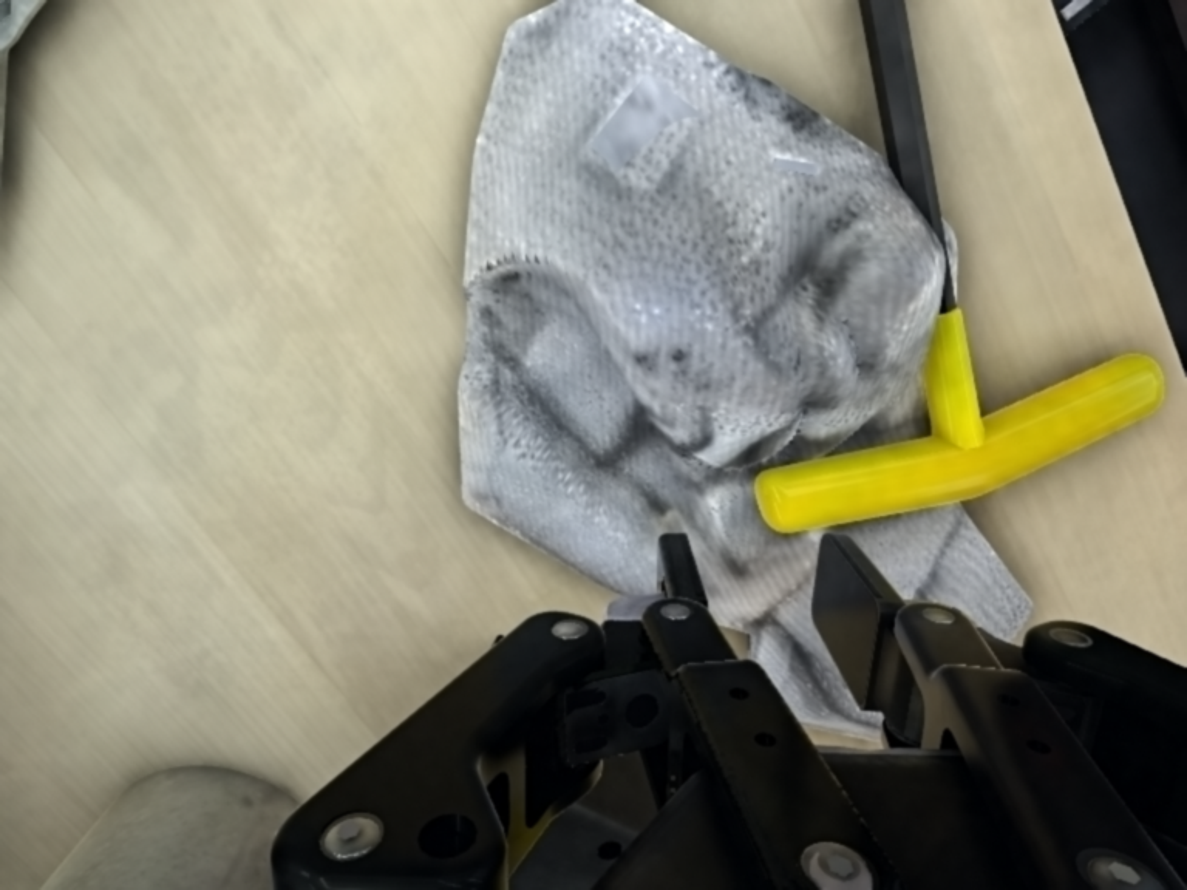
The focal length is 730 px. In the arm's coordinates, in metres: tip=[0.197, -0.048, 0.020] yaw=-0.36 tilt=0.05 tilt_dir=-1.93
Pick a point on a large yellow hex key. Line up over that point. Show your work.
Large yellow hex key: at (847, 485)
Where the gripper would land: (707, 466)
Error right in the image ~ 0.039 m
Error up in the image ~ 0.002 m
Image right, in the arm's axes = (cos(yaw), sin(yaw)) = (cos(-0.36), sin(-0.36)) = (0.936, -0.352)
Image up, in the arm's axes = (-sin(yaw), cos(yaw)) = (0.352, 0.936)
Move = error right * image right + error up * image up = 0.039 * (0.936, -0.352) + 0.002 * (0.352, 0.936) = (0.037, -0.012) m
New position = tip + move = (0.197, -0.048) + (0.037, -0.012) = (0.234, -0.060) m
Distance to move = sqrt(0.037**2 + (-0.012)**2) = 0.039 m
Lined up before the move (within 0.02 m)? 0.039 >= 0.02, so no
